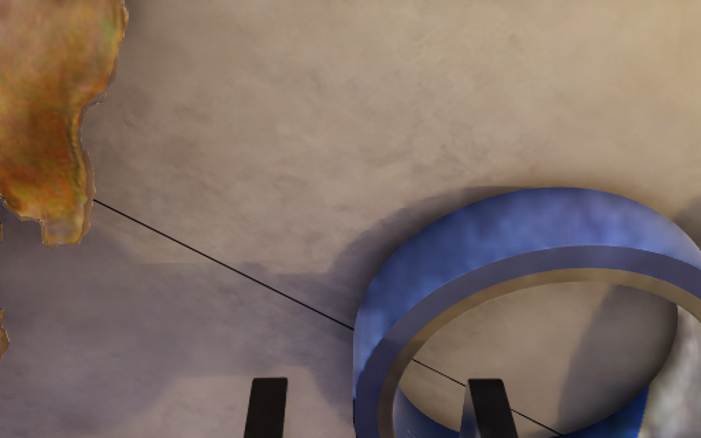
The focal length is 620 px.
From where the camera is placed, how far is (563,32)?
126mm

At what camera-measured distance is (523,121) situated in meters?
0.135

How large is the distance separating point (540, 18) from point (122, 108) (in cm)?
8.9

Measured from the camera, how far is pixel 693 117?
13.4cm

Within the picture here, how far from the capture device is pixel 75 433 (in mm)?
186

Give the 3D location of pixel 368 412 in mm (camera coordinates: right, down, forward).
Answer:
(4, 45, 145)

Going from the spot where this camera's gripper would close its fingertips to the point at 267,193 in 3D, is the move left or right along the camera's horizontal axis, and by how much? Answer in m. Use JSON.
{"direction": "left", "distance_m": 0.025}

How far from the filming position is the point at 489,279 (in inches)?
4.96

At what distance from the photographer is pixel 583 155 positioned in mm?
139

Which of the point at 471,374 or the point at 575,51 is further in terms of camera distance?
the point at 471,374

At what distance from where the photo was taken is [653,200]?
0.475 feet

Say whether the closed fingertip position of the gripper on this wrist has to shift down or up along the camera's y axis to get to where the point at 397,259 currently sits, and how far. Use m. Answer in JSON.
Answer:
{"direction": "up", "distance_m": 0.030}

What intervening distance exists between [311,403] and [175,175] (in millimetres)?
78

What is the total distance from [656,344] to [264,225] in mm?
108

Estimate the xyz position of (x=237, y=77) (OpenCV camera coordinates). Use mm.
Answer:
(-24, -30, 131)

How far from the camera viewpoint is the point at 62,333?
0.166 metres

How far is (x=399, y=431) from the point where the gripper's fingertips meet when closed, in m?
0.028

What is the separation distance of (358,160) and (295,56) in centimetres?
2.7

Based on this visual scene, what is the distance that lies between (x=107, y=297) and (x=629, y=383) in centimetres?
14.3

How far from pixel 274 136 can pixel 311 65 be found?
0.059 feet

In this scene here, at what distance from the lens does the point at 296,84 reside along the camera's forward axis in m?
0.132

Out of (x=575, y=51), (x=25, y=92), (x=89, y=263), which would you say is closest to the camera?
(x=25, y=92)

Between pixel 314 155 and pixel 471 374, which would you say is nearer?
pixel 314 155

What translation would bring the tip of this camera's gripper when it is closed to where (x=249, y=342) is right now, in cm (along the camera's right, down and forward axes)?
(-3.3, -0.6, 3.4)

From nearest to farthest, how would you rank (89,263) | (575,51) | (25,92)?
(25,92) < (575,51) < (89,263)

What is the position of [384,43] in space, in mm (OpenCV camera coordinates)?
(7, -36, 127)

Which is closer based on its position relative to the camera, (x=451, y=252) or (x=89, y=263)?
(x=451, y=252)
